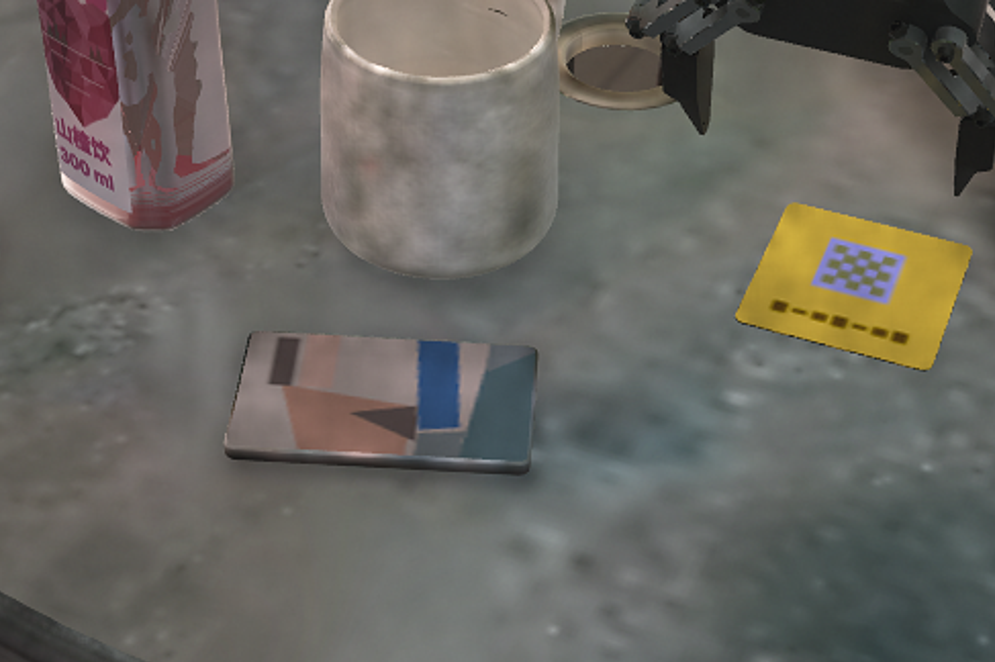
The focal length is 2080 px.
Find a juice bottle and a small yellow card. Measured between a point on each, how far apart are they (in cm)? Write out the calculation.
Juice bottle: pixel (133, 148), depth ≈ 79.1 cm
Small yellow card: pixel (844, 291), depth ≈ 81.6 cm
Difference across the image ≈ 27.9 cm
Depth difference = 81.6 - 79.1 = 2.5 cm
Distance = √(difference across the image² + depth difference²) = √(27.9² + 2.5²) = 28.0 cm
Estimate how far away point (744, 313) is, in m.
0.803
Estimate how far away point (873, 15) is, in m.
0.638
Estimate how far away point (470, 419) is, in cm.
74.3
